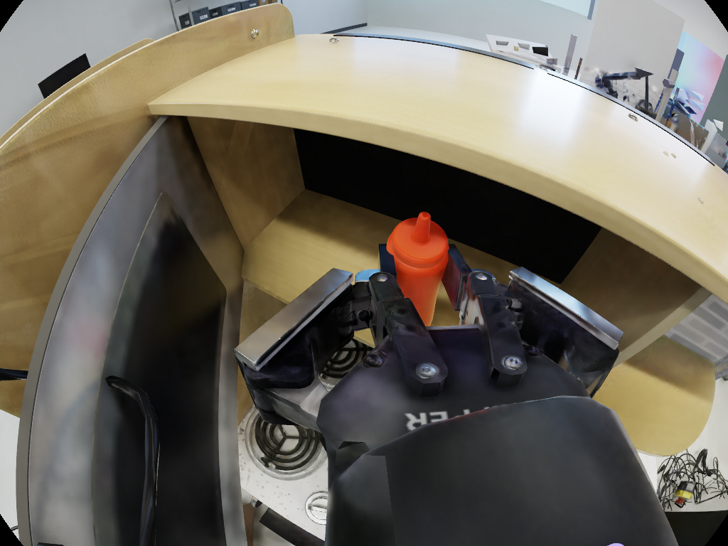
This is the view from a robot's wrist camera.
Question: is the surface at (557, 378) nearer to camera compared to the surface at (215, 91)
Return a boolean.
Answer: true

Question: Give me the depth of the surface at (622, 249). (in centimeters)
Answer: approx. 14.6 centimeters

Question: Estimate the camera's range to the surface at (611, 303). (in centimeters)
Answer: approx. 14.2 centimeters

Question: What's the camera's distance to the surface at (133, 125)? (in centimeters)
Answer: approx. 13.6 centimeters

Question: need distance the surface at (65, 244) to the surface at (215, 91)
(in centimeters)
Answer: approx. 13.2 centimeters

